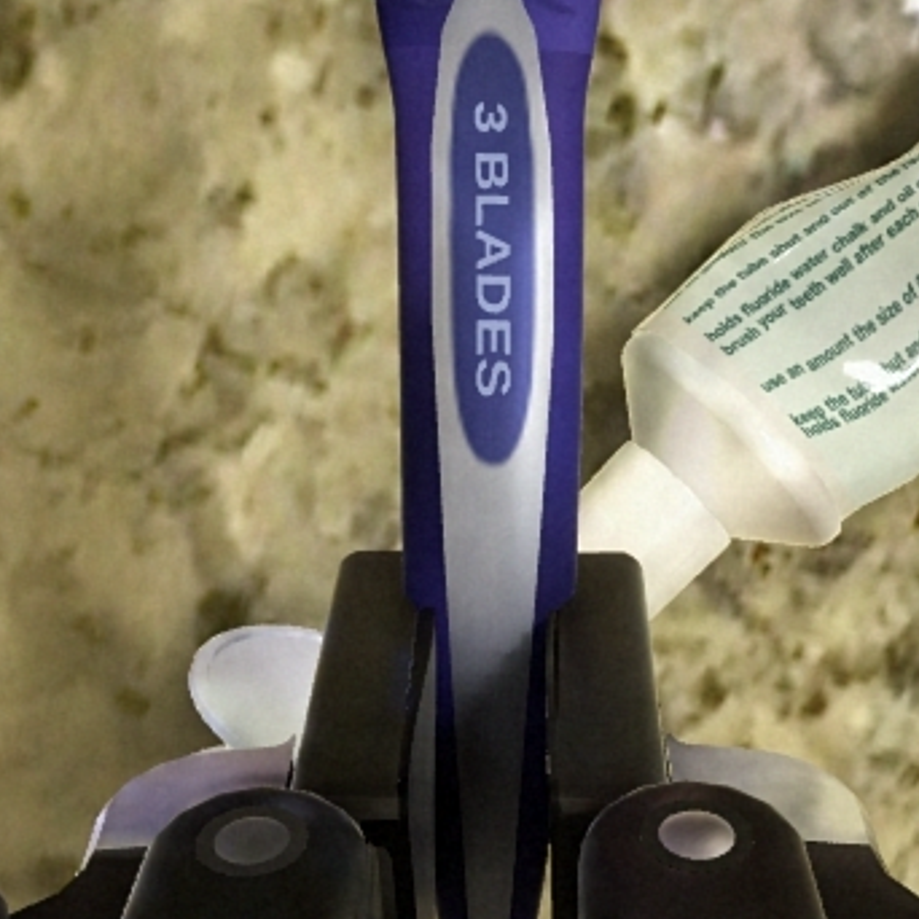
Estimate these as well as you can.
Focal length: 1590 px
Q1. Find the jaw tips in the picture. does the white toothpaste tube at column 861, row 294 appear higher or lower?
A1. higher

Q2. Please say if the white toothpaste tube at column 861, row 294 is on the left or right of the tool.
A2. right

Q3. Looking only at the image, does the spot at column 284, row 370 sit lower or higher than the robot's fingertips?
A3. higher

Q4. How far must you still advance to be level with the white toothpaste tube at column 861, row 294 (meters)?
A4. roughly 0.069 m

